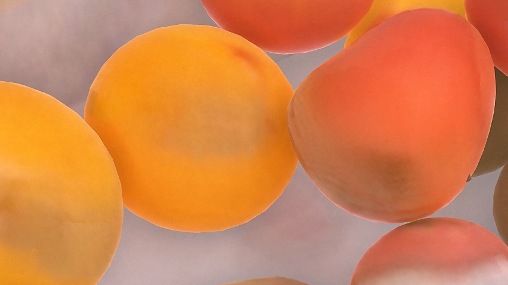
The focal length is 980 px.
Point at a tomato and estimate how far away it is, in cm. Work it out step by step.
Position in the image: (375, 125)
Opposite edges: (315, 185), (491, 56)
Size in pixels = √((491 - 315)² + (185 - 56)²) = 218 px
Real size ≈ 6.0 cm
Depth = focal length · real size / size in pixels = 980 · 6.0 / 218 = 27.0 cm
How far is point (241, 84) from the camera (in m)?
0.29
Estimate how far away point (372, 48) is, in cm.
26.7
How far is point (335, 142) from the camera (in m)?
0.26
